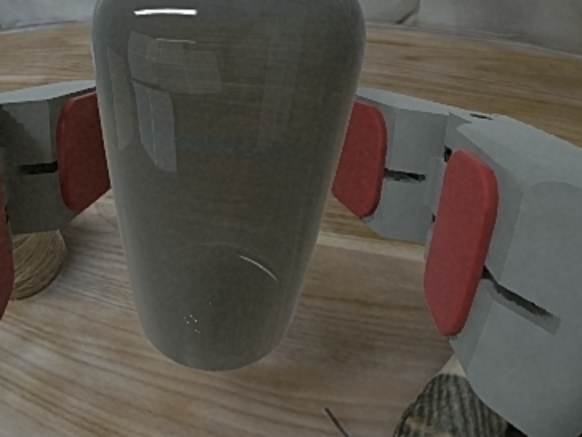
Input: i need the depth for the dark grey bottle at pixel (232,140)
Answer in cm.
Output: 8.4 cm
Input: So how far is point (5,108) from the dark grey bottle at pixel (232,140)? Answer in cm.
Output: 5.5 cm
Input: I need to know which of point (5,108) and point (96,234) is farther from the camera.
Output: Point (96,234)
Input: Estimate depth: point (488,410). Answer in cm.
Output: 19.0 cm
